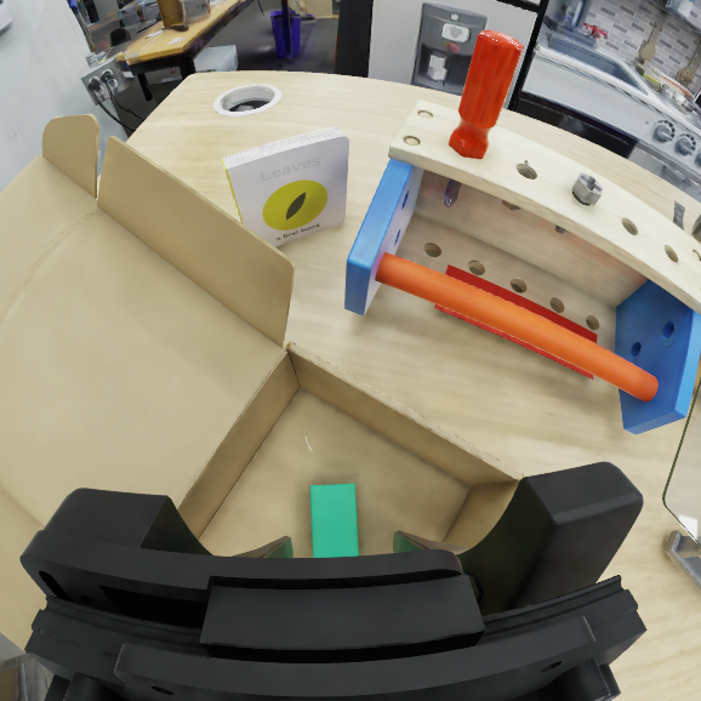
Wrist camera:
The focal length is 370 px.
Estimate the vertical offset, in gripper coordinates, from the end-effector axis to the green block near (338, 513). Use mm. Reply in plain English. The up/down offset of the green block near (338, 513) from the tool axis, in the gripper's frame, is 42mm down.
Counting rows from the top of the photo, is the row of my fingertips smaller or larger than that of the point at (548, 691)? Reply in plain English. The row number is smaller for the fingertips.
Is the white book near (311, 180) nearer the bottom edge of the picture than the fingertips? No.
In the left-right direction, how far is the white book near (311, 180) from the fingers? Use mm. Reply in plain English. The side-to-side move that centers the gripper on the white book near (311, 180) is 17mm to the left.
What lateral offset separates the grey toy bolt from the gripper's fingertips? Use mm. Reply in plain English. Taken left-right from the claw, the grey toy bolt is located 160mm to the right.
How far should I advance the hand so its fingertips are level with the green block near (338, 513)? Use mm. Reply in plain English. Only counting the approach direction, the green block near (338, 513) is forward of the fingertip plane by 57mm.
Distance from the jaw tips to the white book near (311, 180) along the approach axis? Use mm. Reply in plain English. In the pointing direction, the distance still to close between the jaws and the white book near (311, 180) is 178mm.
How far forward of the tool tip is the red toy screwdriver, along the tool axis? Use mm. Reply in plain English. The approach-axis offset between the TCP and the red toy screwdriver is 86mm.
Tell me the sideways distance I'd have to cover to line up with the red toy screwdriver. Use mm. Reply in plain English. The left/right gap between the gripper fingers and the red toy screwdriver measures 74mm to the right.
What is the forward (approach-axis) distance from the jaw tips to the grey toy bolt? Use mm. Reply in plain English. To be level with the grey toy bolt, the gripper must still advance 98mm.
